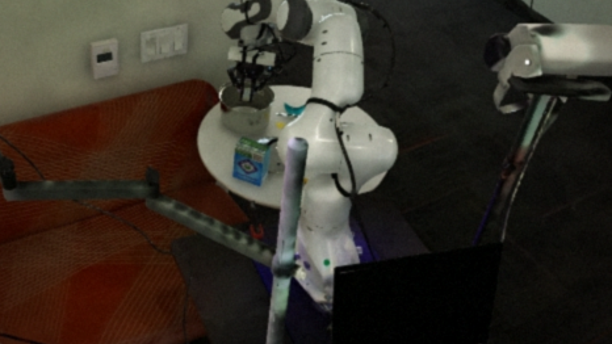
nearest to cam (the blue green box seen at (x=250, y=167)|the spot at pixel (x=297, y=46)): blue green box seen at (x=250, y=167)
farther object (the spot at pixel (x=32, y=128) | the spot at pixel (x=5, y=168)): spot at pixel (x=32, y=128)
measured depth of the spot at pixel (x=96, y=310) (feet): 6.9
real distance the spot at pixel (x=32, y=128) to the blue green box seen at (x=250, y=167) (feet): 2.1
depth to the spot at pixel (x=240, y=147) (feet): 6.9
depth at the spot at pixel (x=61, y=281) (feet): 7.1
